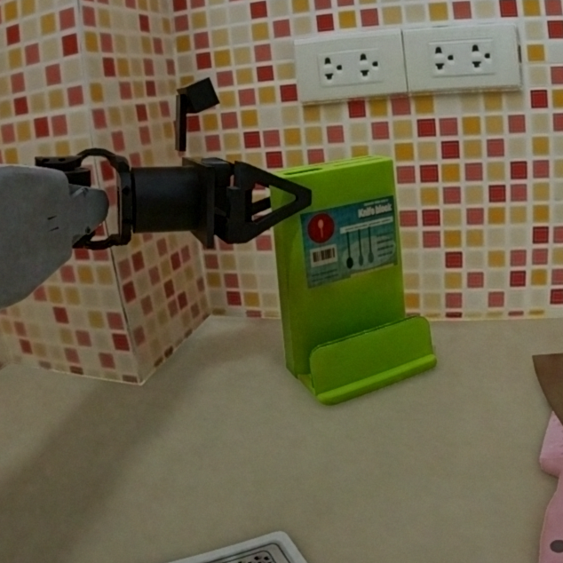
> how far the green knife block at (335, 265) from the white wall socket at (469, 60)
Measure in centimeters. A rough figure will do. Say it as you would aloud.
Twenty-five centimetres
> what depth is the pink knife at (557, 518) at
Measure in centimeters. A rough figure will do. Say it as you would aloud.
Twenty-eight centimetres
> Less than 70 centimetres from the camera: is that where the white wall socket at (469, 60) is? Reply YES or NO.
YES
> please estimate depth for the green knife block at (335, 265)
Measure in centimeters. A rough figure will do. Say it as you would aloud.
Fifty centimetres
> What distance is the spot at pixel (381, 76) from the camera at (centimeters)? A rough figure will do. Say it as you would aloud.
Fifty-two centimetres
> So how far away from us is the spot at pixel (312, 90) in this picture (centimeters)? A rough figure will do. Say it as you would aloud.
Fifty-five centimetres
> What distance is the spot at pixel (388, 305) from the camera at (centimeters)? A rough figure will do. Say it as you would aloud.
Fifty-three centimetres
